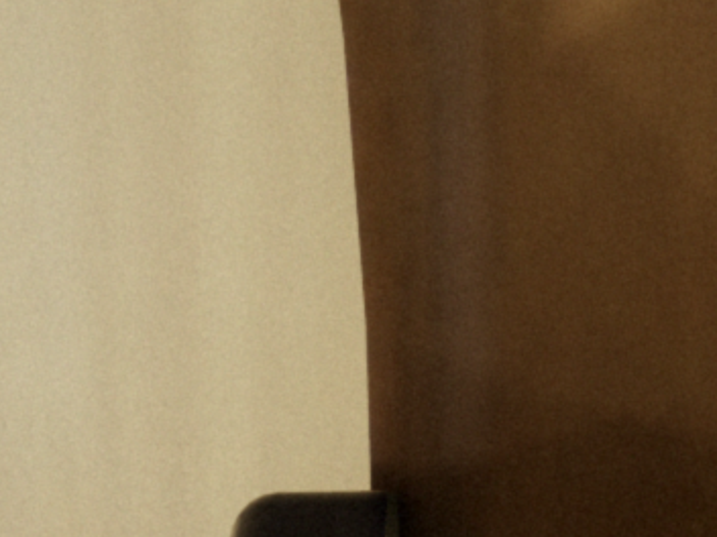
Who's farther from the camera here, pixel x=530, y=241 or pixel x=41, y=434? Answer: pixel x=41, y=434
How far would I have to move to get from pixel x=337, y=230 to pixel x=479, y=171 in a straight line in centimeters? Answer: 8.7 cm
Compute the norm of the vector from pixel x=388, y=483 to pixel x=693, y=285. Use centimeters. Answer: 1.6 cm
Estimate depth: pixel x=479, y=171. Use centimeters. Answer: 6.1 cm
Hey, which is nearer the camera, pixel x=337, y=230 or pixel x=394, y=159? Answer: pixel x=394, y=159
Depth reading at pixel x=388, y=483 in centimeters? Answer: 6.8 cm
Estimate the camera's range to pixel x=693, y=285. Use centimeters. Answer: 6.2 cm
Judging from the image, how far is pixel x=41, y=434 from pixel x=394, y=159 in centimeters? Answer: 10.2 cm
